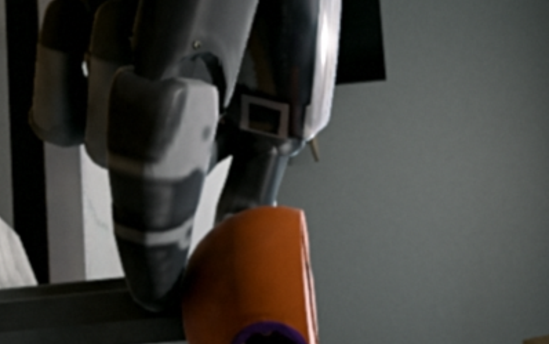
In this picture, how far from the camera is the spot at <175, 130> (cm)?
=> About 11.6 centimeters.
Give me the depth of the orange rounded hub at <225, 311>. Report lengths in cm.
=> About 12.8 centimeters.
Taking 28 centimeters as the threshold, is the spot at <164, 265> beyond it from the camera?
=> No.
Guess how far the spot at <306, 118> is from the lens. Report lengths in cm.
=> About 17.8 centimeters.
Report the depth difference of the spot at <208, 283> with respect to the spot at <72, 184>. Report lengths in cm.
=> About -14.8 centimeters.
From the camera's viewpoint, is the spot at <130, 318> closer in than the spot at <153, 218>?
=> No.
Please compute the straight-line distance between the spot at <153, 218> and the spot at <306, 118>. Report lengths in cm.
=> About 7.1 centimeters.
